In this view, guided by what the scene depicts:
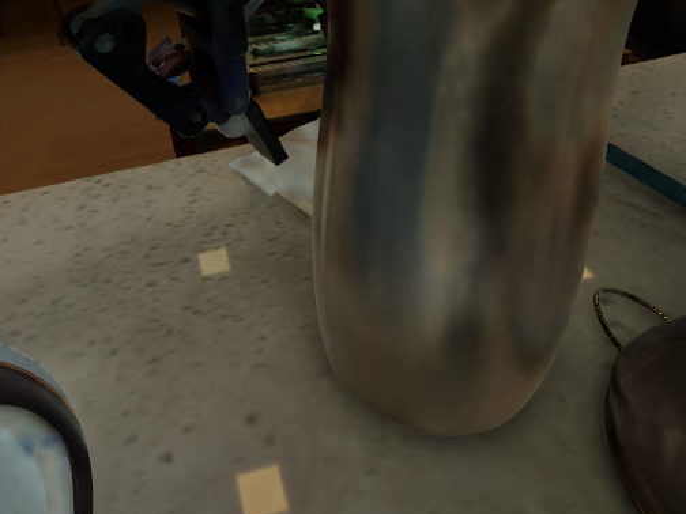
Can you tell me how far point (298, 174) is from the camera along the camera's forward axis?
30.2cm

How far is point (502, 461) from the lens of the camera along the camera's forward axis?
19.8 cm

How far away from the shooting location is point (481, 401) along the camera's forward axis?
180mm

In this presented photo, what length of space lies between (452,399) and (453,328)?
3.2cm

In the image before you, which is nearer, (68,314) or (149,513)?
(149,513)

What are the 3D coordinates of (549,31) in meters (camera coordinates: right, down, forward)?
(0.038, -0.043, 0.104)

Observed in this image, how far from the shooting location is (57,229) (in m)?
0.272

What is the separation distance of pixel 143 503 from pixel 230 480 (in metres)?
0.029

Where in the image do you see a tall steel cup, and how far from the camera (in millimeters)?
[531, 18], 101 millimeters

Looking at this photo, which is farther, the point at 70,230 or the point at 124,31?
the point at 70,230

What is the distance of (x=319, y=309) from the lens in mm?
197

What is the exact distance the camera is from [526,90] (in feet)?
0.371

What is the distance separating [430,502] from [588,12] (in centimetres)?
14.8

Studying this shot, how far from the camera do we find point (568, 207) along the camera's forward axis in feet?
0.458

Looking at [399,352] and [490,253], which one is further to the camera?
[399,352]

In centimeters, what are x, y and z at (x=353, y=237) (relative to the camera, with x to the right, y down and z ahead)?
(0.2, -0.6, 15.1)

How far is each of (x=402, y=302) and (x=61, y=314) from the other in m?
0.163

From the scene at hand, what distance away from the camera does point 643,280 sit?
0.254 meters
